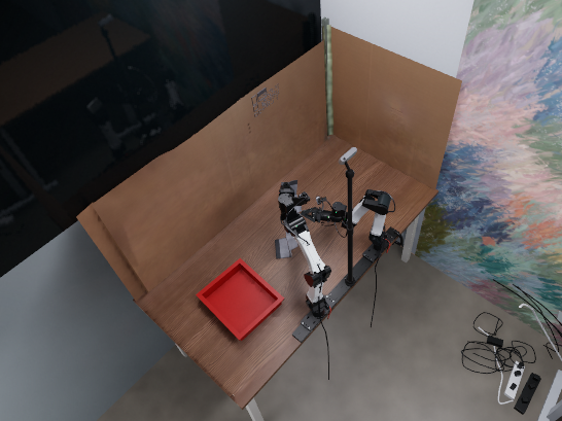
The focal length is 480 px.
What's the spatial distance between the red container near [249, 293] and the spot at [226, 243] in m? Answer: About 0.36 meters
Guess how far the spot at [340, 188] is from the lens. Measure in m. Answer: About 2.87 meters
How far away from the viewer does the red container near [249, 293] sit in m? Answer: About 2.49 meters
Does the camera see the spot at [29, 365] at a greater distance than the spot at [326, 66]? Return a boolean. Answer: False
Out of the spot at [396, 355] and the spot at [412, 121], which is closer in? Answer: The spot at [412, 121]
